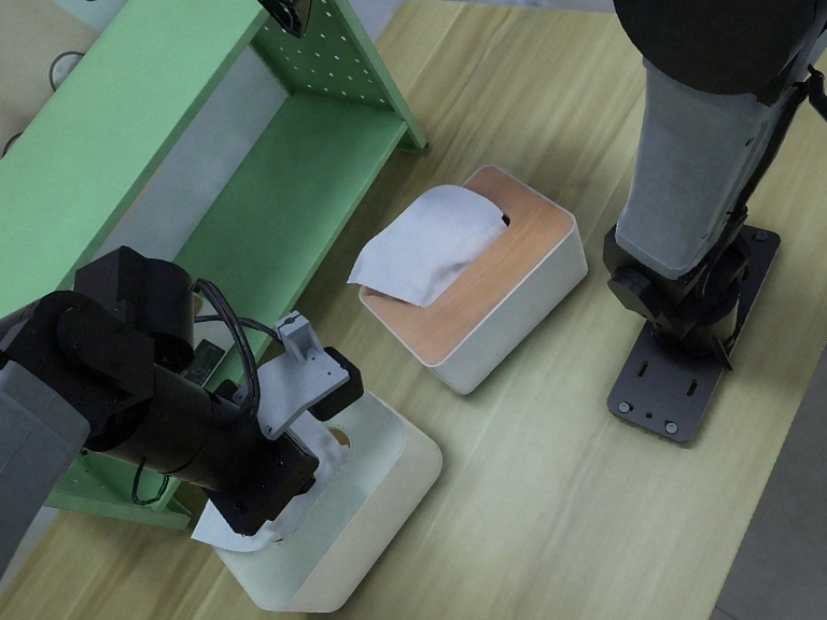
**How long do you think the white tissue seen at (445,241) is? Reply in plain English.**
Measured end to end, the white tissue seen at (445,241) is approximately 4.8 inches.

**open gripper how much for the white tissue seen at (445,241)? Reply in plain English.**
The span of the white tissue seen at (445,241) from edge to edge is 3.2 inches.

**What's the distance to the tissue box seen at (373,526) from the camera position? Reply in plain English.**
From the lens, the tissue box seen at (373,526) is about 20.1 inches away.

